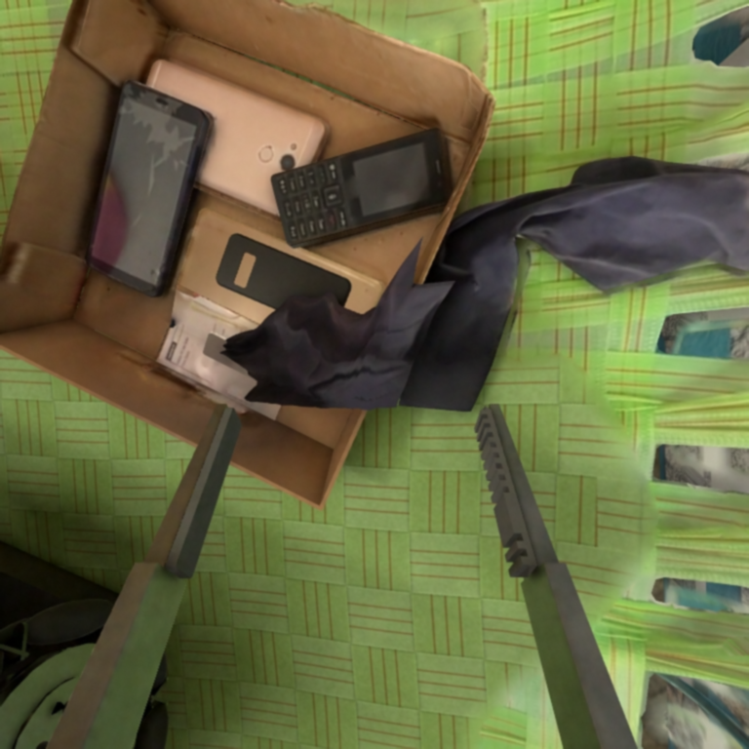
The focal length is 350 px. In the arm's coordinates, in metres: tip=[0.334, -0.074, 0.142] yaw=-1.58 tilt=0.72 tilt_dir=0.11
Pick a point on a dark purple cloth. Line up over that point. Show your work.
Dark purple cloth: at (611, 225)
Spot straight below the gripper: (380, 385)
Gap right in the image ≈ 0.144 m
Gap up in the image ≈ 0.101 m
Image right, in the arm's axes = (cos(yaw), sin(yaw)) = (cos(-1.58), sin(-1.58)) = (-0.009, -1.000)
Image up, in the arm's axes = (-sin(yaw), cos(yaw)) = (1.000, -0.009)
Move = gap right × image right + gap up × image up = 0.144 × (-0.009, -1.000) + 0.101 × (1.000, -0.009) = (0.100, -0.145) m
Goal = tip + move = (0.334, -0.074) + (0.100, -0.145) = (0.434, -0.219) m
Length of the move = √(0.100² + (-0.145)²) = 0.176 m
Already lined up (within 0.02 m)? 0.176 ≥ 0.02, so no
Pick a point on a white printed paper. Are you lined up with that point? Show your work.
White printed paper: at (191, 313)
Spot straight below the gripper: (380, 385)
Gap right in the image ≈ -0.174 m
Gap up in the image ≈ 0.054 m
Image right, in the arm's axes = (cos(yaw), sin(yaw)) = (cos(-1.58), sin(-1.58)) = (-0.009, -1.000)
Image up, in the arm's axes = (-sin(yaw), cos(yaw)) = (1.000, -0.009)
Move = gap right × image right + gap up × image up = -0.174 × (-0.009, -1.000) + 0.054 × (1.000, -0.009) = (0.056, 0.174) m
Goal = tip + move = (0.334, -0.074) + (0.056, 0.174) = (0.390, 0.100) m
Length of the move = √(0.056² + 0.174²) = 0.183 m
Lined up (within 0.02 m)? 0.183 ≥ 0.02, so no
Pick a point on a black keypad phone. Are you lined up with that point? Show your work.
Black keypad phone: at (335, 193)
Spot straight below the gripper: (380, 385)
Gap right in the image ≈ -0.040 m
Gap up in the image ≈ 0.145 m
Image right, in the arm's axes = (cos(yaw), sin(yaw)) = (cos(-1.58), sin(-1.58)) = (-0.009, -1.000)
Image up, in the arm's axes = (-sin(yaw), cos(yaw)) = (1.000, -0.009)
Move = gap right × image right + gap up × image up = -0.040 × (-0.009, -1.000) + 0.145 × (1.000, -0.009) = (0.145, 0.039) m
Goal = tip + move = (0.334, -0.074) + (0.145, 0.039) = (0.479, -0.035) m
Length of the move = √(0.145² + 0.039²) = 0.150 m
Lined up (within 0.02 m)? 0.150 ≥ 0.02, so no
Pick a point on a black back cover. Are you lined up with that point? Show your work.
Black back cover: at (269, 282)
Spot straight below the gripper: (380, 385)
Gap right in the image ≈ -0.100 m
Gap up in the image ≈ 0.079 m
Image right, in the arm's axes = (cos(yaw), sin(yaw)) = (cos(-1.58), sin(-1.58)) = (-0.009, -1.000)
Image up, in the arm's axes = (-sin(yaw), cos(yaw)) = (1.000, -0.009)
Move = gap right × image right + gap up × image up = -0.100 × (-0.009, -1.000) + 0.079 × (1.000, -0.009) = (0.080, 0.099) m
Goal = tip + move = (0.334, -0.074) + (0.080, 0.099) = (0.414, 0.025) m
Length of the move = √(0.080² + 0.099²) = 0.127 m
Lined up (within 0.02 m)? 0.127 ≥ 0.02, so no
